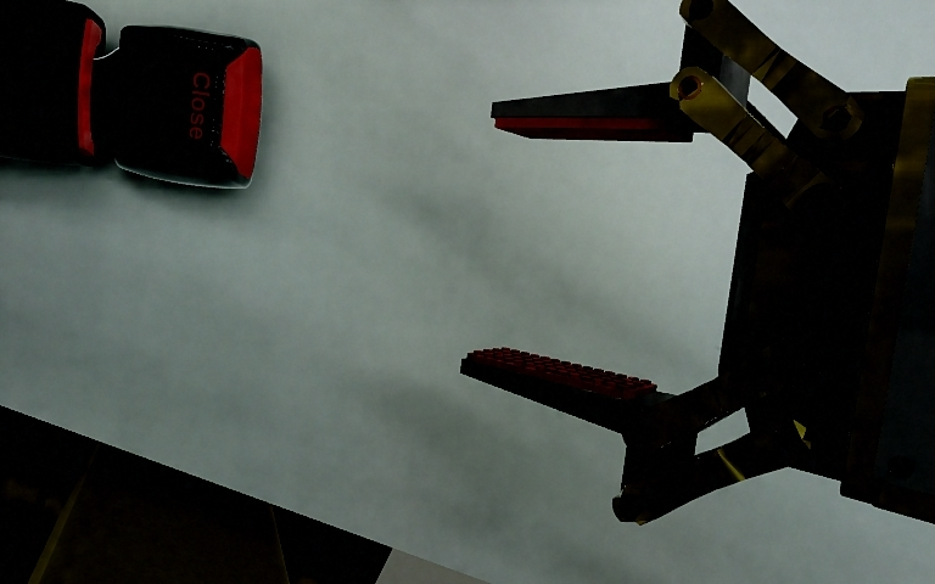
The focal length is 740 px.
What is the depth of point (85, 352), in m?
0.268
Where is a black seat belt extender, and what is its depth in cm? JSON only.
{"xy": [213, 89], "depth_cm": 24.5}
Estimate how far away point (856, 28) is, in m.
0.368
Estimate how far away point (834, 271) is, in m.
0.170
